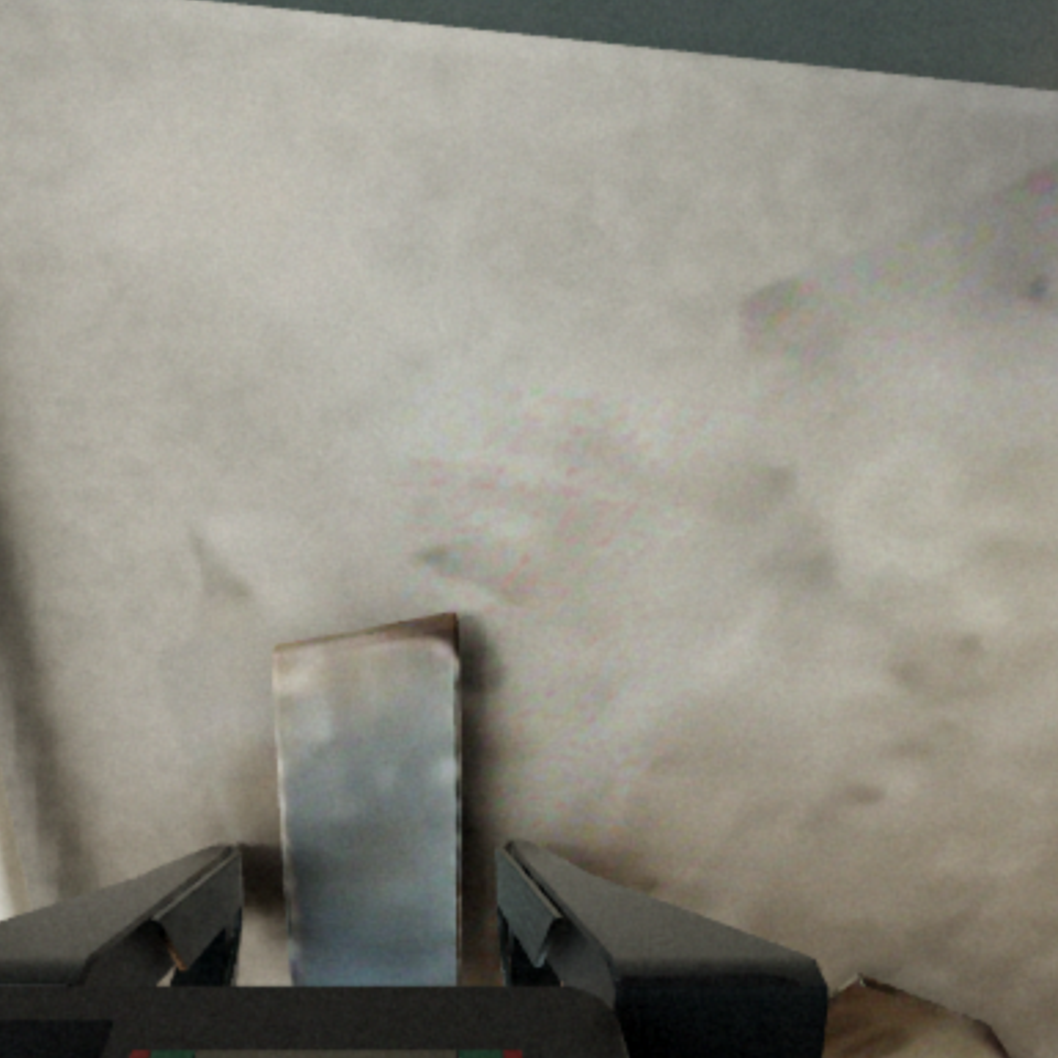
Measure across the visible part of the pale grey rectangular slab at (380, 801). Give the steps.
Physical span ≈ 2.8 cm
Edge pixels: (280, 804), (461, 799)
Span in pixels = √((461 - 280)² + (804 - 799)²) = 181 px
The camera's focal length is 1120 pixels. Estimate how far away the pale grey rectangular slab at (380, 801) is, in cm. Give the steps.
Distance from the camera = focal length × physical span / span in pixels = 1120 × 2.8 / 181 = 17.3 cm
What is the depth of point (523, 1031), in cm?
9.8
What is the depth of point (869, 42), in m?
0.135
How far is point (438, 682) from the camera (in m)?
0.164
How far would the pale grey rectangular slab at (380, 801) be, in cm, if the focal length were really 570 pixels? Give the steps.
Distance from the camera = focal length × physical span / span in pixels = 570 × 2.8 / 181 = 8.8 cm
